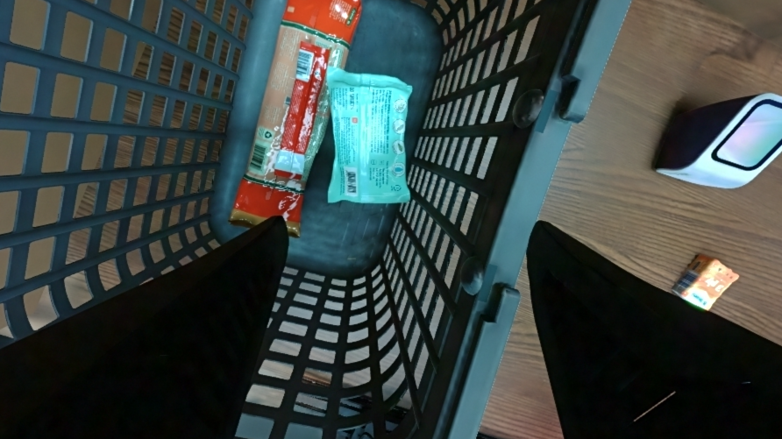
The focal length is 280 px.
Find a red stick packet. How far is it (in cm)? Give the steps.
Pixel: (303, 102)
Edge pixels: (288, 177), (315, 45)
Span in the image = sqrt((315 - 288)^2 + (177 - 45)^2) = 135 px
Real span: about 15.2 cm
Depth = focal length * real span / span in the image = 280 * 15.2 / 135 = 31.5 cm
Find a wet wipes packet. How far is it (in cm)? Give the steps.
Pixel: (375, 112)
Edge pixels: (367, 202), (369, 73)
Span in the image = sqrt((369 - 367)^2 + (202 - 73)^2) = 129 px
Real span: about 12.2 cm
Depth = focal length * real span / span in the image = 280 * 12.2 / 129 = 26.5 cm
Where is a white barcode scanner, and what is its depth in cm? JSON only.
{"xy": [749, 122], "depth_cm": 37.2}
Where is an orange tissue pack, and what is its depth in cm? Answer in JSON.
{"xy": [714, 278], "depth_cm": 43.3}
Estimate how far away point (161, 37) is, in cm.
22.3
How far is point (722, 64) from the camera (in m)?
0.414
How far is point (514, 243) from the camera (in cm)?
13.9
